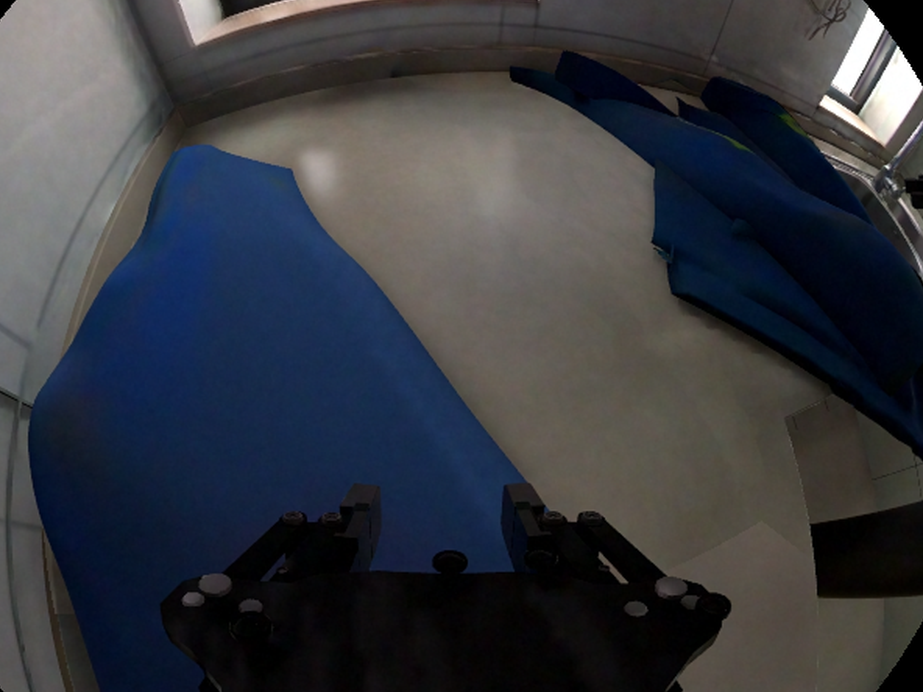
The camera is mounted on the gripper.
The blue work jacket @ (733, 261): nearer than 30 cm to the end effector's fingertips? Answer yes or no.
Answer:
No
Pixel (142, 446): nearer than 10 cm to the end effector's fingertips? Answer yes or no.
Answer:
No
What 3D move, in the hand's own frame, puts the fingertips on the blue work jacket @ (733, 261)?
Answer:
Right: 30.5 cm, then up: 13.5 cm, then forward: 20.0 cm
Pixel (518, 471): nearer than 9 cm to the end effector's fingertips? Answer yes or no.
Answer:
No
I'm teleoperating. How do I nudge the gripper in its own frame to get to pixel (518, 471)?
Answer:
Right: 5.0 cm, then down: 3.3 cm, then forward: 11.8 cm
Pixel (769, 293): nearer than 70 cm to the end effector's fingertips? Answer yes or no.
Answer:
Yes
